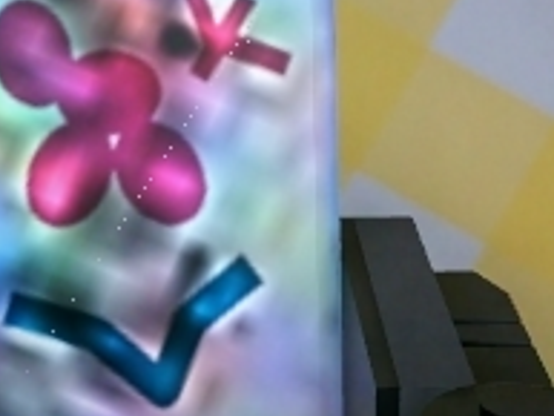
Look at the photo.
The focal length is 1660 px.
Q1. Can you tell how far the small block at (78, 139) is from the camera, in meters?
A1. ~0.130 m

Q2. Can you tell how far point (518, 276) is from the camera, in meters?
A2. ~0.315 m

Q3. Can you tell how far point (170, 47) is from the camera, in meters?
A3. ~0.130 m

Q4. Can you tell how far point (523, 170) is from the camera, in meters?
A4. ~0.314 m

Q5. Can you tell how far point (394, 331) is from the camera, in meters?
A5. ~0.118 m

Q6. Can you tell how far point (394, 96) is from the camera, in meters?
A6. ~0.312 m

